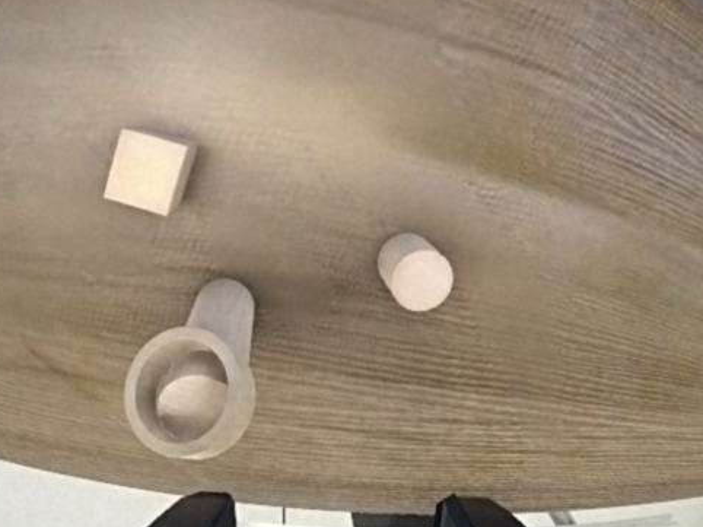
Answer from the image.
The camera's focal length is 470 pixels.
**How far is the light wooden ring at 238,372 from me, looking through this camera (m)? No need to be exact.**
Roughly 0.14 m from the viewpoint.

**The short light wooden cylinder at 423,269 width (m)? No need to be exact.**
My estimate is 0.03 m.

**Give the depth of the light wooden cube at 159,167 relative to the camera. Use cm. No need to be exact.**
It's about 17 cm away.

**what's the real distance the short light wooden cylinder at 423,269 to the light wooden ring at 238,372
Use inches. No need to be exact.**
About 4 in.

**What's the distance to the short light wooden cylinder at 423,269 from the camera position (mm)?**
Roughly 201 mm from the viewpoint.

